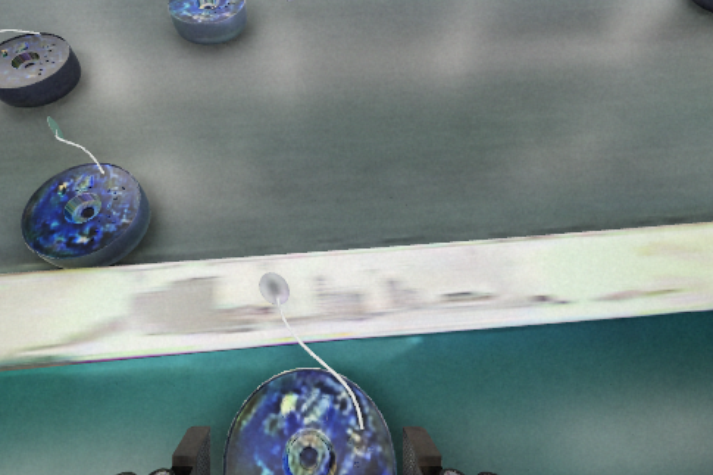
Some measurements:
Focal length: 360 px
Can you tell me how I should move the hand, sideways, vertically and forward or back, to get to the surface at column 68, row 387? In millimeters, please. Answer: left: 110; up: 7; forward: 38
Would a 100mm advance of the TCP along its approach vector fall short of the surface at column 419, row 0? True or false? Answer: true
How far must the end effector travel sideways and vertically to aim directly at the surface at column 419, row 0? In millimeters, please. Answer: right: 107; up: 296
